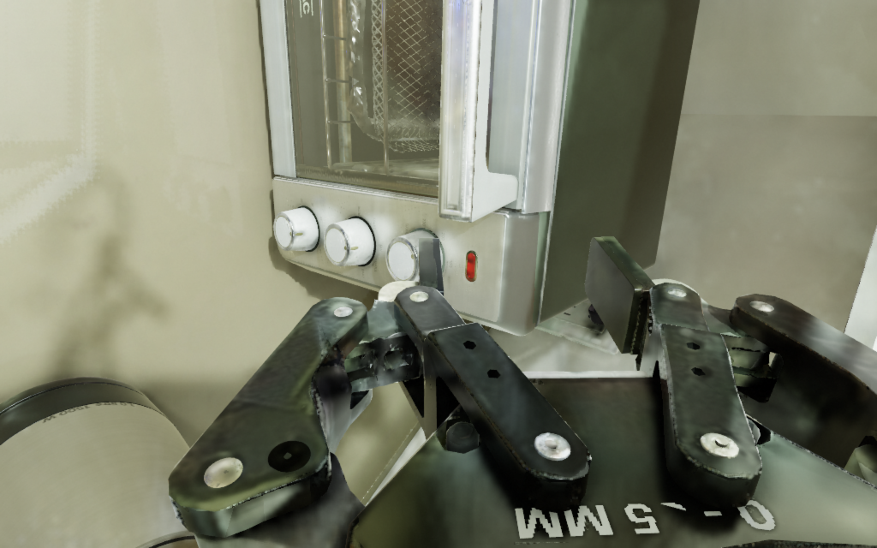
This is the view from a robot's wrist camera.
Among pixel (x=373, y=254) and pixel (x=637, y=180), the end effector's fingertips are closer to pixel (x=373, y=254).
To center pixel (x=513, y=357) on the tool axis, the gripper moves 7.2 centimetres to the right and 27.6 centimetres down.
Ignoring sideways offset, pixel (x=513, y=357) is ahead of the fingertips along the gripper's pointing direction by 30.0 centimetres.
